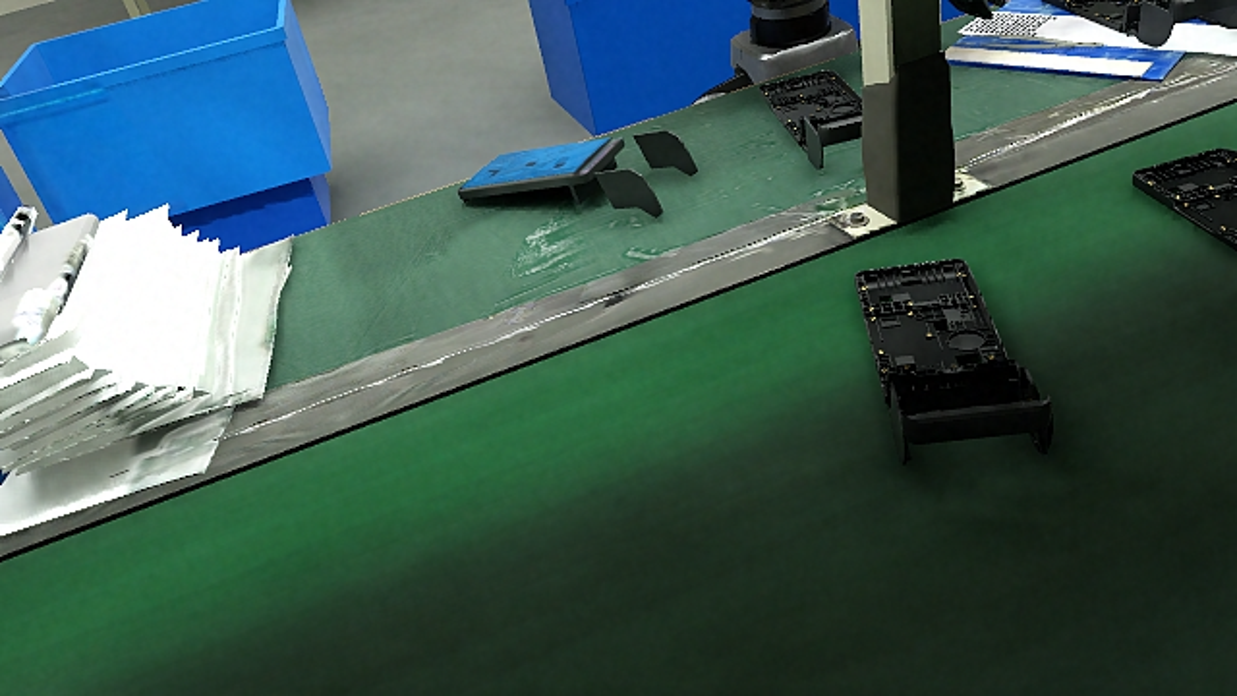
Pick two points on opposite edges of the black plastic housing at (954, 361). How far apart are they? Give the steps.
Real size ~ 7.9 cm
Edges: (879, 381), (1004, 349)
Size in pixels = sqrt((1004 - 879)**2 + (381 - 349)**2) = 129 px
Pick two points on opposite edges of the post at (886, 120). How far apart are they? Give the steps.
Real size ~ 14.8 cm
Edges: (860, 24), (914, 218)
Size in pixels = sqrt((914 - 860)**2 + (218 - 24)**2) = 201 px
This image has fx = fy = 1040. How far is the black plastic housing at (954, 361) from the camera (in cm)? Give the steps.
Distance = focal length * real size / size in pixels = 1040 * 7.9 / 129 = 63.7 cm
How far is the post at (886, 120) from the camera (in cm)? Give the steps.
Distance = focal length * real size / size in pixels = 1040 * 14.8 / 201 = 76.6 cm
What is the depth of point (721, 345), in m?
0.707
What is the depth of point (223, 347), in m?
0.804
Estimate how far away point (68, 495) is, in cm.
69.4
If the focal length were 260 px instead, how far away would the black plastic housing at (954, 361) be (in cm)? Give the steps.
Distance = focal length * real size / size in pixels = 260 * 7.9 / 129 = 15.9 cm
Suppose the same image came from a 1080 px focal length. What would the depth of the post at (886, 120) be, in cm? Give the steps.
Distance = focal length * real size / size in pixels = 1080 * 14.8 / 201 = 79.5 cm
